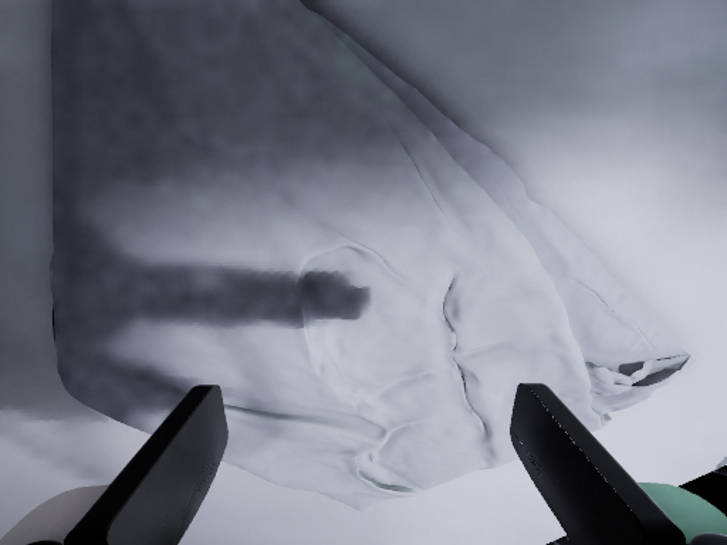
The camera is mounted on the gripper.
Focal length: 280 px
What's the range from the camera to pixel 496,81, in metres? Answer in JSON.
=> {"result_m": 0.108}
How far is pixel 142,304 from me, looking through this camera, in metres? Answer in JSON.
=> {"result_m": 0.149}
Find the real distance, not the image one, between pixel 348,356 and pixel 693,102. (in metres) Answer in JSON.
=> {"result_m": 0.190}
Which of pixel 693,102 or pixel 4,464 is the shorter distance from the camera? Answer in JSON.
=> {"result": "pixel 693,102"}
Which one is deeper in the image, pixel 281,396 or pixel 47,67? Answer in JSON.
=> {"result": "pixel 281,396"}
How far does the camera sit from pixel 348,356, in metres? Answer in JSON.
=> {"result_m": 0.166}
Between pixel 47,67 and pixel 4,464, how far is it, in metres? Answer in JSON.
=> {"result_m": 0.459}
